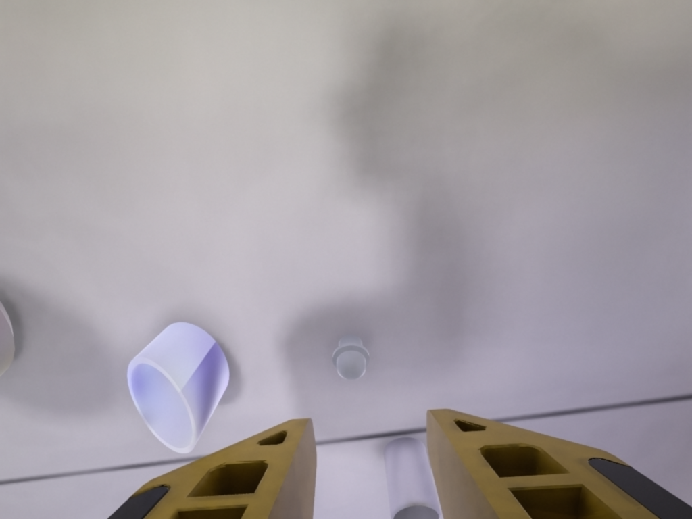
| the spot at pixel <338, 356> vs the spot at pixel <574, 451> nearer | The spot at pixel <574, 451> |
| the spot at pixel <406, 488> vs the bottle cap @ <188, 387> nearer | The bottle cap @ <188, 387> |
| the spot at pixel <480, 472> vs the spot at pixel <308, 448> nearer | The spot at pixel <480, 472> |
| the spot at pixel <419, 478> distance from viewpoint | 0.12 metres |
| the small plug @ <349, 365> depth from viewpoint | 0.10 metres |
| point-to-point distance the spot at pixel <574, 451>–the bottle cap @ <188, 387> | 0.09 metres |
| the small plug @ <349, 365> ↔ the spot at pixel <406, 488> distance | 0.05 metres |
